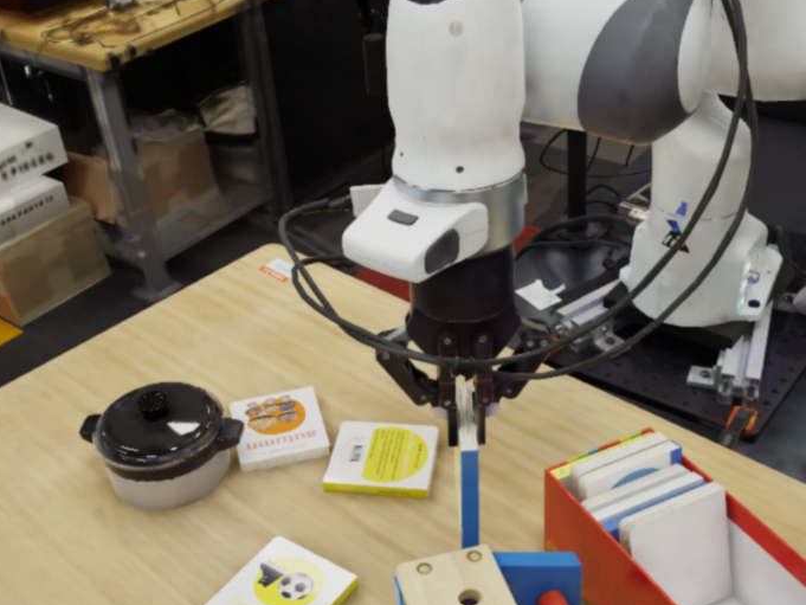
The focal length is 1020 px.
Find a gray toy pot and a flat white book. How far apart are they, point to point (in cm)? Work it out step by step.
Gray toy pot: at (181, 486), depth ≈ 95.5 cm
Flat white book: at (374, 452), depth ≈ 99.2 cm
Difference in the image plane ≈ 18.3 cm
Depth difference = 99.2 - 95.5 = 3.7 cm
Total distance = sqrt(difference in the image plane^2 + depth difference^2) = sqrt(18.3^2 + 3.7^2) = 18.7 cm
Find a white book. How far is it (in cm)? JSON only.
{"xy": [469, 531], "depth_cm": 79.5}
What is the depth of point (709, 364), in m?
1.276
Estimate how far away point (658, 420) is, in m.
1.010
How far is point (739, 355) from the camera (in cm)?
121.2
